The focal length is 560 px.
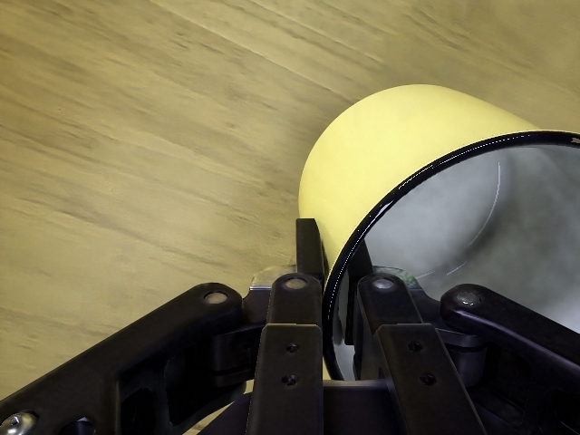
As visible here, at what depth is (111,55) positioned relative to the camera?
23.0 centimetres

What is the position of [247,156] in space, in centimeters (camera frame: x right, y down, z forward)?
(-1.9, -2.8, 25.7)

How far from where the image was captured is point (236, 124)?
250mm

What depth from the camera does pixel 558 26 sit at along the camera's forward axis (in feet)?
0.84

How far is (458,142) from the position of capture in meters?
0.14

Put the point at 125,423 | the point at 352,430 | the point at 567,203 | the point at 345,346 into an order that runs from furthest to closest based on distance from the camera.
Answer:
1. the point at 567,203
2. the point at 345,346
3. the point at 125,423
4. the point at 352,430

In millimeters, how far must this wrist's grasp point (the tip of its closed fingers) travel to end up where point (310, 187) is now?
21

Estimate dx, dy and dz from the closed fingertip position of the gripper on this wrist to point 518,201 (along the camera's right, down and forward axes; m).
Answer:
(0.074, -0.015, 0.030)

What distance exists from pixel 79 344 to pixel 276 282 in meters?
0.19

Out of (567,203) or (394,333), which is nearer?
(394,333)

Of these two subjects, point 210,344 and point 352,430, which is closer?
point 352,430

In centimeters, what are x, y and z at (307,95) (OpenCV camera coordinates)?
(0.8, -5.5, 25.0)

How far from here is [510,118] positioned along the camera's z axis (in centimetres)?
15.4

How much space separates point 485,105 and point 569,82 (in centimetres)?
13.3

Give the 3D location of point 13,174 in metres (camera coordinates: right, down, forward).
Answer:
(-0.120, -0.019, 0.243)

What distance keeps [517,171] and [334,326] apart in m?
0.10

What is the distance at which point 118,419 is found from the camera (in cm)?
9.8

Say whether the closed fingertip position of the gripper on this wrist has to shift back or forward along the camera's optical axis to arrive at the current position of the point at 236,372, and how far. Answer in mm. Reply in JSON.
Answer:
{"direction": "back", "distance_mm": 49}

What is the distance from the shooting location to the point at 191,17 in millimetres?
229

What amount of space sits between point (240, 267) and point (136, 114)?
90 mm

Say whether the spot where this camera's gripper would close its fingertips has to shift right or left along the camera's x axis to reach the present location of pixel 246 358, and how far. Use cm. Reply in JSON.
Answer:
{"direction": "left", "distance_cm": 2.2}

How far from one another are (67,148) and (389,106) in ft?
0.47

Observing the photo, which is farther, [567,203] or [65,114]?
[65,114]

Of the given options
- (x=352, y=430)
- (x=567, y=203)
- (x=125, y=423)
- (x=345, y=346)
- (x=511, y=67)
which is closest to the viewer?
(x=352, y=430)

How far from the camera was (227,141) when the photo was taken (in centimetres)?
25.3

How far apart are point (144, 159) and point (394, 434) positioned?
18.8cm

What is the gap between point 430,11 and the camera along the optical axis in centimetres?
24.4
